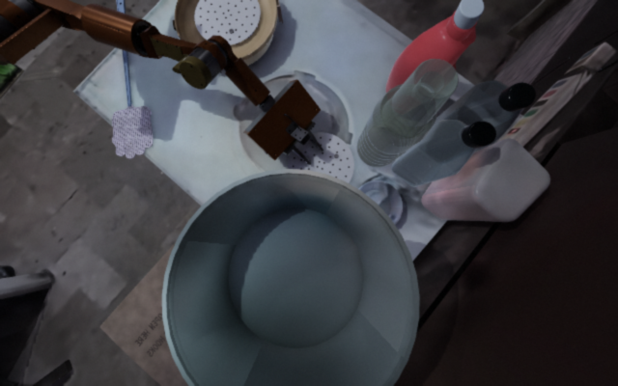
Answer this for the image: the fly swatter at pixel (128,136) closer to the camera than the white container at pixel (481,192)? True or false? False
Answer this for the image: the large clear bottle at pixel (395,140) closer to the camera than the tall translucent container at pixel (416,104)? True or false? False
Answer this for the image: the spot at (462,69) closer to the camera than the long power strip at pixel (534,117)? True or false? False
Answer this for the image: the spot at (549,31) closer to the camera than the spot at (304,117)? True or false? False
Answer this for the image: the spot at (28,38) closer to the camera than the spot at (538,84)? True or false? True
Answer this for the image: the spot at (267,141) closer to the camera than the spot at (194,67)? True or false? False
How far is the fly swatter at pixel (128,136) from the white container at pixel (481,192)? Taking depth into account, the fly swatter at pixel (128,136) and the white container at pixel (481,192) are 80.6 centimetres apart.
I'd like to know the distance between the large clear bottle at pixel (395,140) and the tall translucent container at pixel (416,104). Going straight from the large clear bottle at pixel (395,140) to the tall translucent container at pixel (416,104) covers 8.7 centimetres.
